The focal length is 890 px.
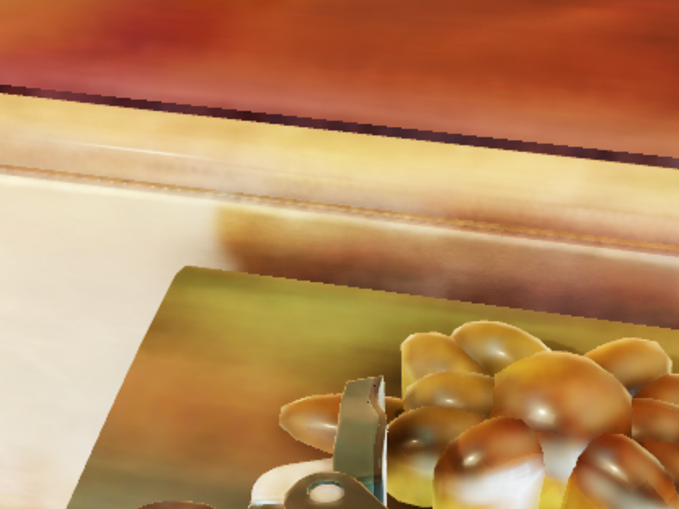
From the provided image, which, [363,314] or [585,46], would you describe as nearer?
[363,314]

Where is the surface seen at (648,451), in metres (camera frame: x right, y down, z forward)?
(0.054, 0.035, 0.153)

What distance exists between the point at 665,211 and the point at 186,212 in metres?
0.11

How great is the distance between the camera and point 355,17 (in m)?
0.27

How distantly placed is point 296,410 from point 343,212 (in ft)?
0.16

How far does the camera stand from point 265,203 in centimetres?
21.1

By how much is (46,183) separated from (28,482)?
17.5 cm

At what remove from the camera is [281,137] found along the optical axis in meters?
0.21

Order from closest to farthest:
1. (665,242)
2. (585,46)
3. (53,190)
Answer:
(665,242) < (53,190) < (585,46)

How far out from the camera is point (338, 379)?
0.19m

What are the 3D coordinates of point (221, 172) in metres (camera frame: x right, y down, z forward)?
(-0.027, -0.019, 0.212)

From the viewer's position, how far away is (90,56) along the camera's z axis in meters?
0.26

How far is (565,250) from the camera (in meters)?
0.20

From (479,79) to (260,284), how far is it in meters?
0.09

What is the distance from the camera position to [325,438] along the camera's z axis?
0.582 ft

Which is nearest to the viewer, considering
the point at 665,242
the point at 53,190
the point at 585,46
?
the point at 665,242

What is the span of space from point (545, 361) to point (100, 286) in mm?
137

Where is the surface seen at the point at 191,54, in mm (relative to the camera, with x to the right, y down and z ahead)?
(-42, -57, 260)

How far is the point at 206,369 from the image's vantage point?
195 millimetres

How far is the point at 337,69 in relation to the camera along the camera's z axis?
252 mm

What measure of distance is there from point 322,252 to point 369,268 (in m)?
0.01

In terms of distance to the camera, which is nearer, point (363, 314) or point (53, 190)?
point (363, 314)
